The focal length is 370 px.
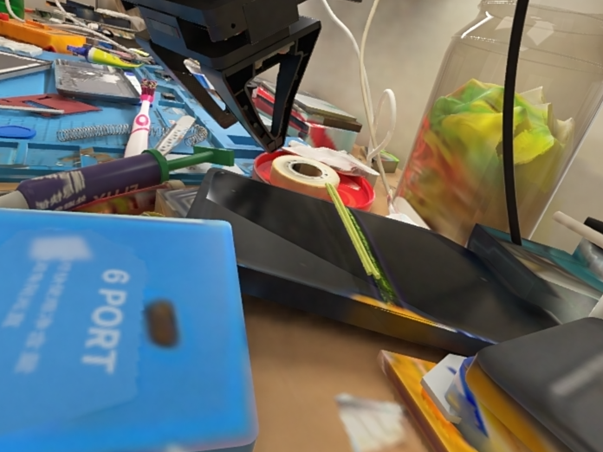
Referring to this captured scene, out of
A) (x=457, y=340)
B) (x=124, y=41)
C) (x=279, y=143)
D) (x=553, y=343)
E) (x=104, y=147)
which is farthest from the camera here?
(x=124, y=41)

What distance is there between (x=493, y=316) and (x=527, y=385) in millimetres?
67

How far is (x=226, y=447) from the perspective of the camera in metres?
0.077

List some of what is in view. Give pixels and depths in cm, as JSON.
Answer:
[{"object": "pink white toothbrush", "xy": [143, 125], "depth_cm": 29.6}, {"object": "purple flux tube", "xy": [82, 190], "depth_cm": 18.8}]

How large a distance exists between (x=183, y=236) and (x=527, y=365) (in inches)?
4.64

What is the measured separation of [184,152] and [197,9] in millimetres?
159

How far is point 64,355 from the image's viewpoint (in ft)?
0.277

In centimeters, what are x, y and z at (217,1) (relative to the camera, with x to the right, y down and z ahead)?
(-3.6, -9.6, 15.2)

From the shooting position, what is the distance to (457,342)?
0.158 meters

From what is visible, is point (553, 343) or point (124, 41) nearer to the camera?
point (553, 343)

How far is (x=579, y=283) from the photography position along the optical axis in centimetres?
19.5

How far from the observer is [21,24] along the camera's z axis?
1.867ft

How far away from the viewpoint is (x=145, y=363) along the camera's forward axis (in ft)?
0.287

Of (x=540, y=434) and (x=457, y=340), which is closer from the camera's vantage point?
(x=540, y=434)

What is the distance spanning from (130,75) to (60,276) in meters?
0.490

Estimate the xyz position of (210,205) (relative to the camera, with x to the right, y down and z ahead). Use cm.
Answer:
(-4.4, -1.1, 18.1)

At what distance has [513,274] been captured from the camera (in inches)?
8.06

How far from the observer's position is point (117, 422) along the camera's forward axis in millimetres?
76
